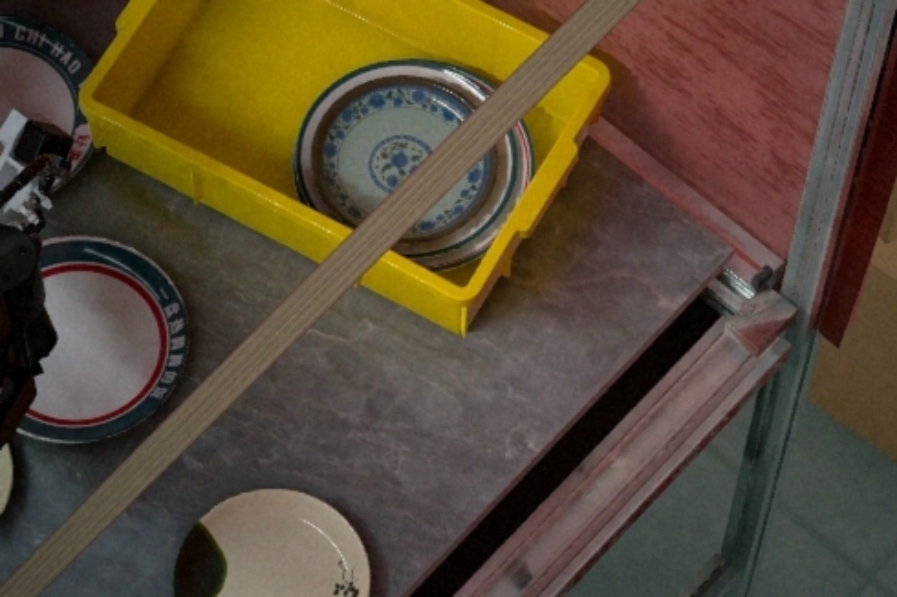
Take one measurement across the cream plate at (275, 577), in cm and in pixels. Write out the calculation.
Physical size ~ 15.1 cm
Edge pixels: (172, 581), (369, 581)
Apparent size = 369 - 172 = 197 px
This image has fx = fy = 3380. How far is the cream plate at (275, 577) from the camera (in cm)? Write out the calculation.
Depth = focal length * physical size / apparent size = 3380 * 15.1 / 197 = 259.1 cm
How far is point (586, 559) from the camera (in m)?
2.70
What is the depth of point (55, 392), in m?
2.67
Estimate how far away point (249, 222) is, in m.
2.74
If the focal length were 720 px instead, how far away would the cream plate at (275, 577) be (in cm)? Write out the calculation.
Depth = focal length * physical size / apparent size = 720 * 15.1 / 197 = 55.2 cm
